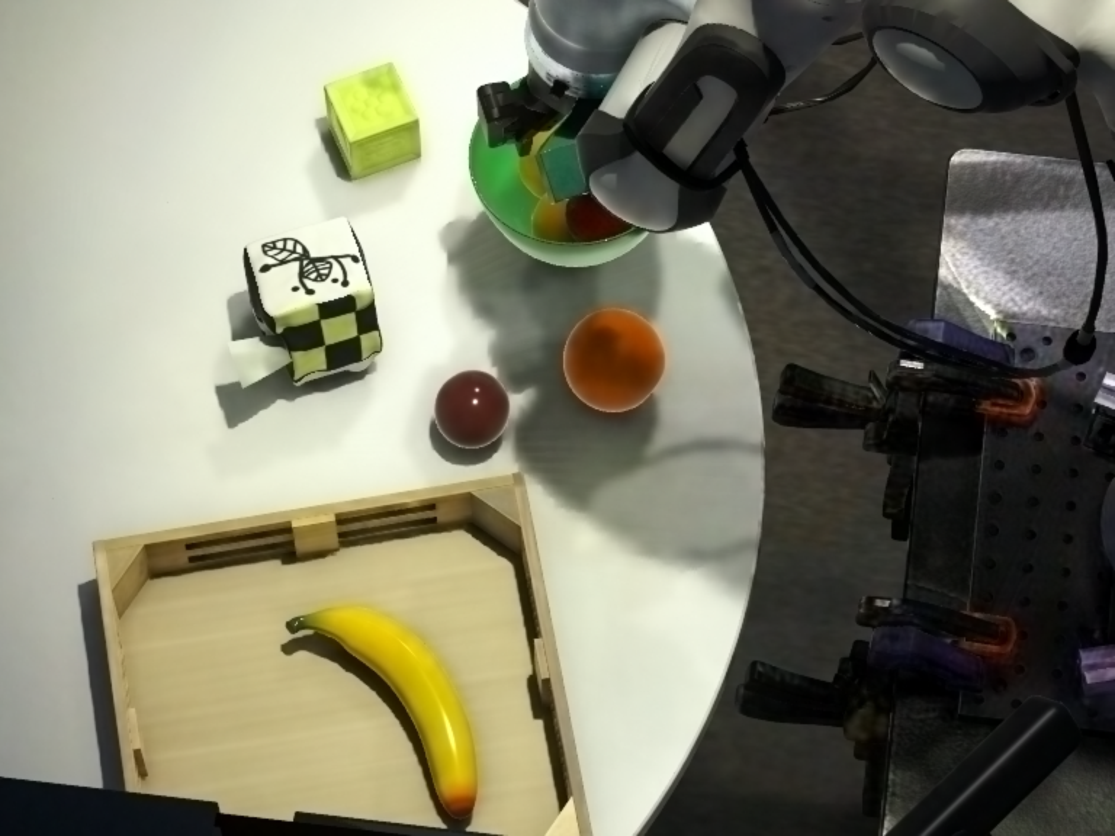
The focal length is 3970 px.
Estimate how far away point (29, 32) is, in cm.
297.8
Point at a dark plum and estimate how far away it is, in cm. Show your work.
Pixel: (460, 399)
Opposite edges: (471, 370), (471, 448)
Apparent size = 448 - 370 = 78 px
Real size ≈ 5.5 cm
Distance from the camera = focal length × real size / apparent size = 3970 × 5.5 / 78 = 279.9 cm
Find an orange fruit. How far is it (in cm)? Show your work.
Pixel: (633, 366)
Opposite edges: (577, 396), (649, 323)
Apparent size = √((649 - 577)² + (396 - 323)²) = 103 px
Real size ≈ 7.2 cm
Distance from the camera = focal length × real size / apparent size = 3970 × 7.2 / 103 = 277.5 cm
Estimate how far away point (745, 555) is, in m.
2.765
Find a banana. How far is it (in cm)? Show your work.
Pixel: (414, 674)
Opposite edges: (330, 608), (477, 775)
Apparent size = √((477 - 330)² + (775 - 608)²) = 222 px
Real size ≈ 15.5 cm
Distance from the camera = focal length × real size / apparent size = 3970 × 15.5 / 222 = 277.2 cm
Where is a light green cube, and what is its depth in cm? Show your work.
Pixel: (365, 111)
Opposite edges: (357, 74), (390, 168)
Apparent size = √((390 - 357)² + (168 - 74)²) = 100 px
Real size ≈ 7.4 cm
Distance from the camera = focal length × real size / apparent size = 3970 × 7.4 / 100 = 293.8 cm
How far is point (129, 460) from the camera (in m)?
2.808
